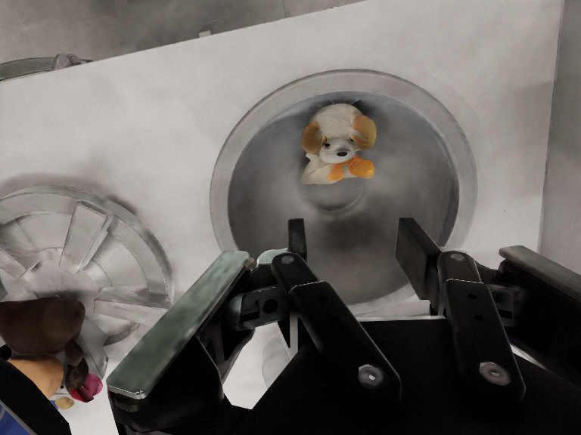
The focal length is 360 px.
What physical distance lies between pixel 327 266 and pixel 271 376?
90 millimetres

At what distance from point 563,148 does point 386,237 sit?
0.123m

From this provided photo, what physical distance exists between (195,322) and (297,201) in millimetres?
201

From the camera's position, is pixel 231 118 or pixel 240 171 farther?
pixel 240 171

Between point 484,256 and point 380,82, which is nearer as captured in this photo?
point 380,82

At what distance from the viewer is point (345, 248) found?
0.286 meters

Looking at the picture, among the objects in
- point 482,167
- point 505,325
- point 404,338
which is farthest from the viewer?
point 482,167

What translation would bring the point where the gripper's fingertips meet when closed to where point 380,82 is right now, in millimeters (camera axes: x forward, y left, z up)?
(18, -20, 80)

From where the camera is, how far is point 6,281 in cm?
24.0

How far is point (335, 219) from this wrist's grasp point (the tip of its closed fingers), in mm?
118

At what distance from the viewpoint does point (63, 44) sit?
1.888 feet

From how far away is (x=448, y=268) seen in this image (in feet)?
0.387

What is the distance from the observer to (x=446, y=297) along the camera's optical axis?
0.101m

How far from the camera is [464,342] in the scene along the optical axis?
8.2 centimetres

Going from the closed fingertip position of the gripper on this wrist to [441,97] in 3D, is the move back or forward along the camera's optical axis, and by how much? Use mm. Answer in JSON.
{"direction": "forward", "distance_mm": 22}

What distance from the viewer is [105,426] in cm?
30.6

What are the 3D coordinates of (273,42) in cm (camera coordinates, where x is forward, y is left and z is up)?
(18.4, 0.9, 9.1)

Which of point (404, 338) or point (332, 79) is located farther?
point (332, 79)

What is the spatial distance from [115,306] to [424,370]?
7.87 inches

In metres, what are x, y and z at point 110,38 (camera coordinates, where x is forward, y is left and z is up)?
(0.572, 0.289, 0.288)

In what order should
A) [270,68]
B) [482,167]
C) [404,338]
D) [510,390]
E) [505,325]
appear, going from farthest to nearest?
[482,167] → [270,68] → [505,325] → [404,338] → [510,390]

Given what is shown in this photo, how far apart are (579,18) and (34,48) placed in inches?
28.05

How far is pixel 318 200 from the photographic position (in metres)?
0.287

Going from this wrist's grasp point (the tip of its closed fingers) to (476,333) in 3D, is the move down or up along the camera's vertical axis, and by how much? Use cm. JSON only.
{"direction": "down", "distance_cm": 2.0}

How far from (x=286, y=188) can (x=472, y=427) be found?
0.221 metres

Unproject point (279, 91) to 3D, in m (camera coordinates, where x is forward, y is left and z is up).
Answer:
(0.193, 0.006, 0.069)

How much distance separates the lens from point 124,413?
0.243ft
